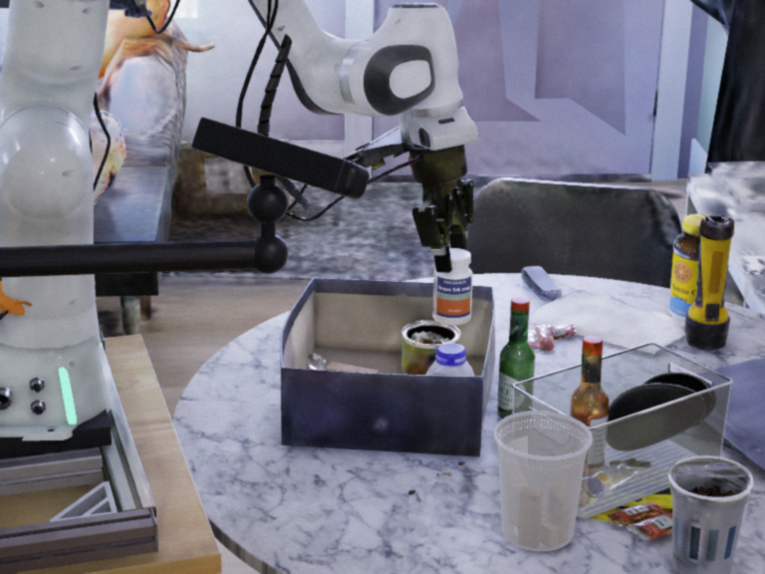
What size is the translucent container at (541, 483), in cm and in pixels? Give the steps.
Physical size ≈ 17.0 cm
Edge pixels: (543, 410), (543, 551)
Size in pixels = 551 - 410 = 141 px
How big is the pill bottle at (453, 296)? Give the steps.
Physical size ≈ 8.3 cm
Edge pixels: (453, 267), (453, 325)
Size in pixels = 325 - 267 = 58 px
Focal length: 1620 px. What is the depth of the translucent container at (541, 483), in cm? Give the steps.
Depth = focal length · physical size / size in pixels = 1620 · 17.0 / 141 = 195.3 cm
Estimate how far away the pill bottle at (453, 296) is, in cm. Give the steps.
Depth = focal length · physical size / size in pixels = 1620 · 8.3 / 58 = 231.8 cm
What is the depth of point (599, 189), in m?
2.975
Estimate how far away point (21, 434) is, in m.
1.943
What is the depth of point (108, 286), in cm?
375.1
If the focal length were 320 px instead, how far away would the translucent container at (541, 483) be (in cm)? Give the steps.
Depth = focal length · physical size / size in pixels = 320 · 17.0 / 141 = 38.6 cm
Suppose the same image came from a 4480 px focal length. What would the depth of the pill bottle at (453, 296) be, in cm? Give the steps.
Depth = focal length · physical size / size in pixels = 4480 · 8.3 / 58 = 641.1 cm
